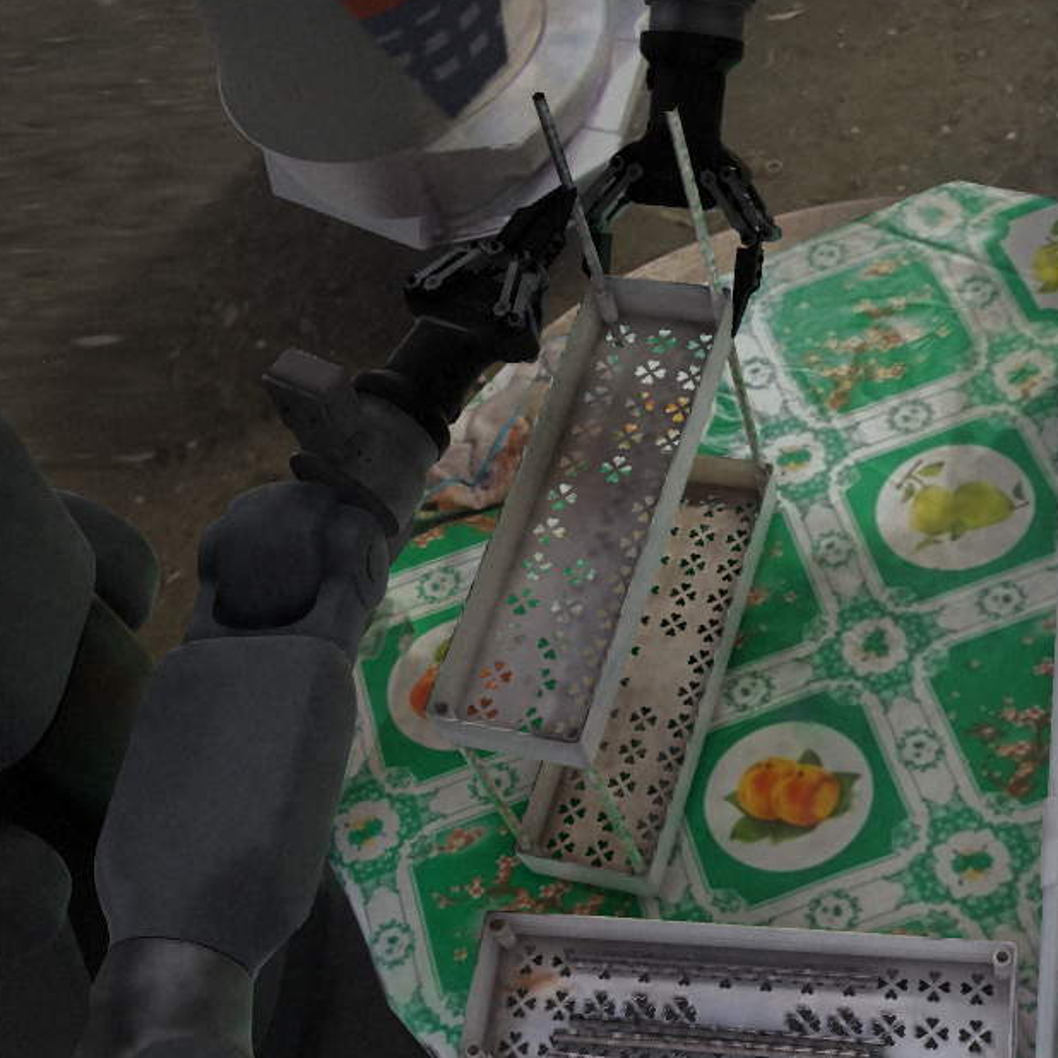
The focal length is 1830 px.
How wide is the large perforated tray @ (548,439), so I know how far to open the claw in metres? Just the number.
0.105

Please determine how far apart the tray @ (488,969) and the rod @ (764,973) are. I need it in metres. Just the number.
0.178

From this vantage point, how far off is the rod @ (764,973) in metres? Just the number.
1.151

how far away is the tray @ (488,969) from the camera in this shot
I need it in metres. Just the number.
1.178

